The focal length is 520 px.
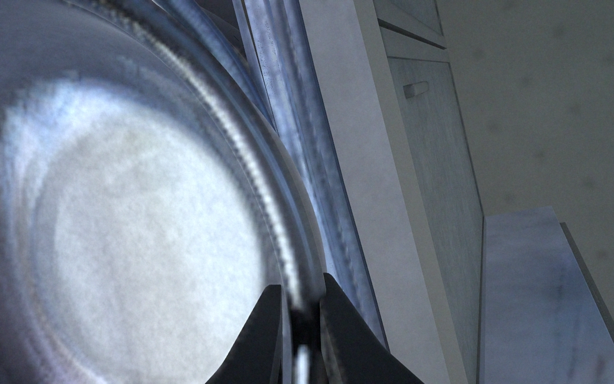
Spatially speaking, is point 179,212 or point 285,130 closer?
point 179,212

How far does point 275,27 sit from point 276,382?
0.611 ft

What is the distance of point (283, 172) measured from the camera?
0.312 feet

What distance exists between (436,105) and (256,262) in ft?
1.502

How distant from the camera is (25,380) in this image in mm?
182

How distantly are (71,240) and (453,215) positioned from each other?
405mm

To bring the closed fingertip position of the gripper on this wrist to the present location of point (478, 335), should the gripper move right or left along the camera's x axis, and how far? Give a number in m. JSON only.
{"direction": "right", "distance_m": 0.167}

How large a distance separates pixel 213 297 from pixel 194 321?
11 millimetres

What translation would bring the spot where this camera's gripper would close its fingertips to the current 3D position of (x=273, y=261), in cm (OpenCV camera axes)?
(-0.8, -0.4, 3.6)

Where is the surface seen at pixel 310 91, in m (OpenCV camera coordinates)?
(0.002, -0.046, 0.240)

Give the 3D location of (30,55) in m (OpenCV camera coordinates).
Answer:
(-0.080, -0.039, 0.152)

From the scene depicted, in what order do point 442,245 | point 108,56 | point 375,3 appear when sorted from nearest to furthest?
point 108,56 → point 375,3 → point 442,245

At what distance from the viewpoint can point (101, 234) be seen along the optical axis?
0.178 m

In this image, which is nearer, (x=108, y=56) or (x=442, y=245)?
(x=108, y=56)

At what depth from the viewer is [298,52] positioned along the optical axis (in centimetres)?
23.8

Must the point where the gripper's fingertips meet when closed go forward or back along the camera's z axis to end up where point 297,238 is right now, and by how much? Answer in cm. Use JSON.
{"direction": "back", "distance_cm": 2.1}

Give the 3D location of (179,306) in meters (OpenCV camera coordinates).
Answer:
(-0.042, 0.037, 0.171)

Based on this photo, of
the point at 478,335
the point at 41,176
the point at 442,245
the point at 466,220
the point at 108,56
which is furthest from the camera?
the point at 466,220

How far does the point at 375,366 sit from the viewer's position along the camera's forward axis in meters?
0.072

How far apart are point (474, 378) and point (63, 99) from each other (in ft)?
1.251

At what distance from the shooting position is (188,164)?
0.525 ft

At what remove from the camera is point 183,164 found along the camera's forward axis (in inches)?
6.34

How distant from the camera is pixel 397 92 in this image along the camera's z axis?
1.178ft

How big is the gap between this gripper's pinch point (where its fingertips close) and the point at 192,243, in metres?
0.063

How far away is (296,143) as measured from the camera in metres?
0.250

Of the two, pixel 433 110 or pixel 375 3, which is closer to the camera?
pixel 375 3

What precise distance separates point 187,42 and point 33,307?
5.34 inches
